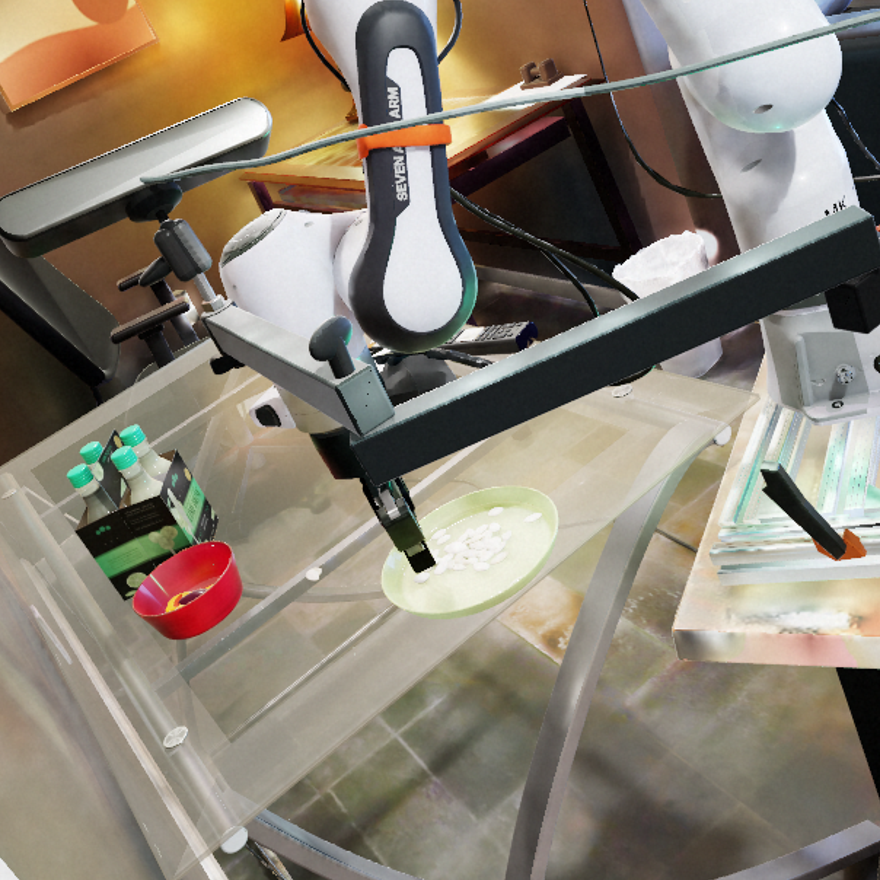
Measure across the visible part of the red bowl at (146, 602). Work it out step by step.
True span ≈ 10.7 cm
Opposite edges: (147, 622), (235, 563)
Span in the image = √((235 − 147)² + (622 − 563)²) = 106 px
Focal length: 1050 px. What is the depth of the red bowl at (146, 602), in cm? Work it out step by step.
Distance from the camera = focal length × true span ÷ span in the image = 1050 × 10.7 ÷ 106 = 106.0 cm
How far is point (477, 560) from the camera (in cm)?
101.8
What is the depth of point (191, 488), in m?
1.286
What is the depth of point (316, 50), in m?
0.864
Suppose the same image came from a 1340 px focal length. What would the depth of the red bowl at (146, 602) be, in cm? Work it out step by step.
Distance from the camera = focal length × true span ÷ span in the image = 1340 × 10.7 ÷ 106 = 135.3 cm
